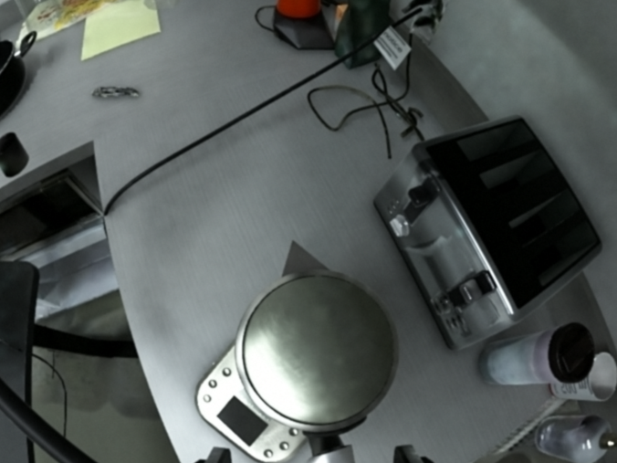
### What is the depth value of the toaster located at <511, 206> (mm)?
360 millimetres

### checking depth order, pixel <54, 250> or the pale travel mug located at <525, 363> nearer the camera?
the pale travel mug located at <525, 363>

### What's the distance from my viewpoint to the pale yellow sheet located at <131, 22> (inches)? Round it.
28 inches

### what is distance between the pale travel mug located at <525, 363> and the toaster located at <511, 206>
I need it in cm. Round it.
19 centimetres

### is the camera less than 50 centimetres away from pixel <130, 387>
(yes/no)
no

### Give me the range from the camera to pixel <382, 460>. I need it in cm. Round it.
40 centimetres

